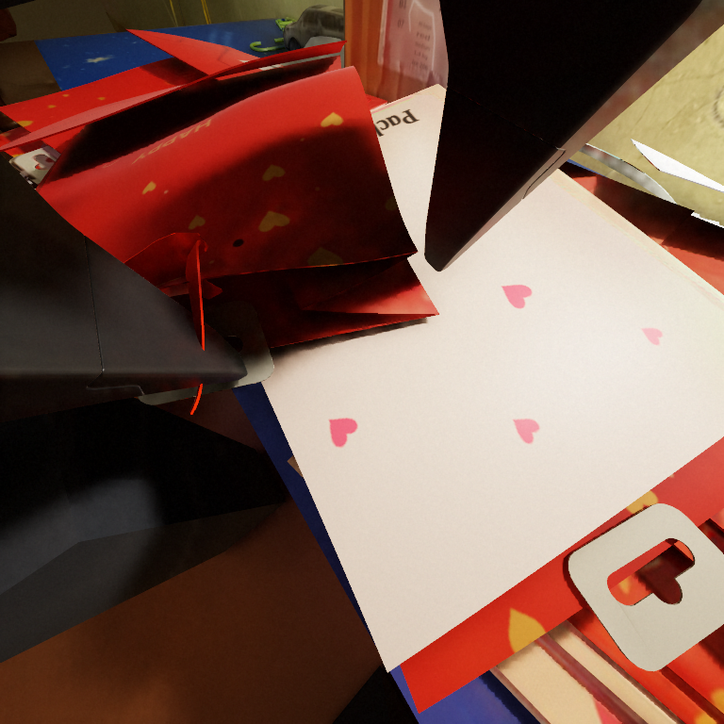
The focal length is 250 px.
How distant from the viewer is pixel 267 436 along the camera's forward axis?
0.154m

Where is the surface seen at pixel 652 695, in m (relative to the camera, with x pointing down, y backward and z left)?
(0.128, -0.094, -0.111)

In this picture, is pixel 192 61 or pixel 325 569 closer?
pixel 192 61

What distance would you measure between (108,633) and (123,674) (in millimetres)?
69

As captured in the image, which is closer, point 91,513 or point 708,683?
point 708,683

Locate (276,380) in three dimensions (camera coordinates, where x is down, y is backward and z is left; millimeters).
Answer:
(8, -102, 35)

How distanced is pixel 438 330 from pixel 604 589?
0.102 m

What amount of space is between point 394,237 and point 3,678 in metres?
0.892

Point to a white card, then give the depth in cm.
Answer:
[672, 168], 16.2 cm

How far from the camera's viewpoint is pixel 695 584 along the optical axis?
0.260ft

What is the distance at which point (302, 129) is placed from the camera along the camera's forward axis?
100 millimetres

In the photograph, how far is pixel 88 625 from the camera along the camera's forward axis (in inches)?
17.39

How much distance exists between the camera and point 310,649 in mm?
441

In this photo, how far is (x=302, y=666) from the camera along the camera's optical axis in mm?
431

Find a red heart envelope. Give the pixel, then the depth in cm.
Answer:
(161, 182), 10.4 cm

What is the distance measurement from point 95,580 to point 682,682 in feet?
1.083

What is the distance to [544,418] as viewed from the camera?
0.089m

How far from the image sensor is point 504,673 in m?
0.103

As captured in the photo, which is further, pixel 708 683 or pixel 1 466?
pixel 1 466
